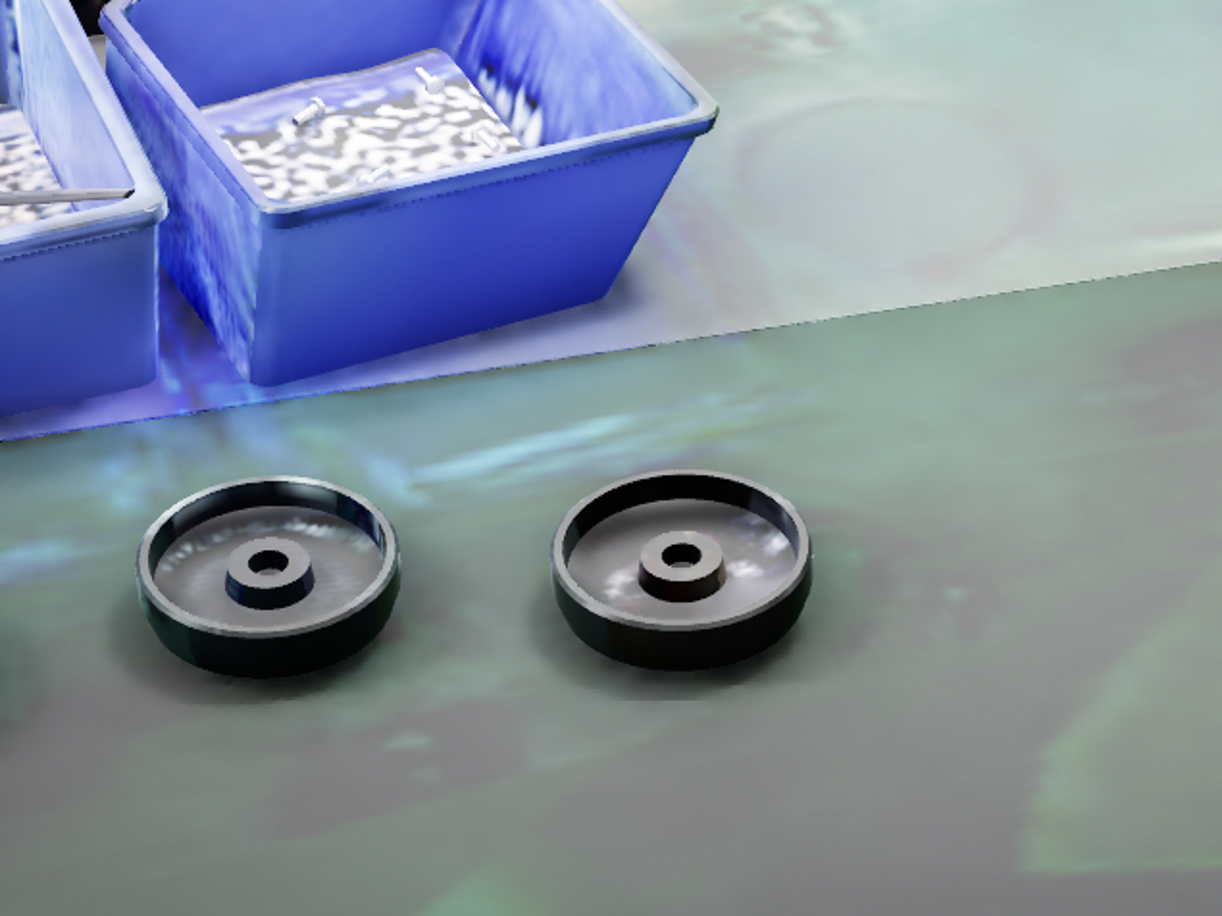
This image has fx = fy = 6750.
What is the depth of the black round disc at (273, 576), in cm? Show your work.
True span ≈ 6.3 cm
Edge pixels: (138, 587), (399, 566)
Span in the image = sqrt((399 - 138)^2 + (587 - 566)^2) = 262 px
Distance from the camera = focal length * true span / span in the image = 6750 * 6.3 / 262 = 162.3 cm
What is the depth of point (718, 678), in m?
1.633
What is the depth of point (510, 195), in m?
1.714
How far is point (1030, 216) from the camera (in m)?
1.790
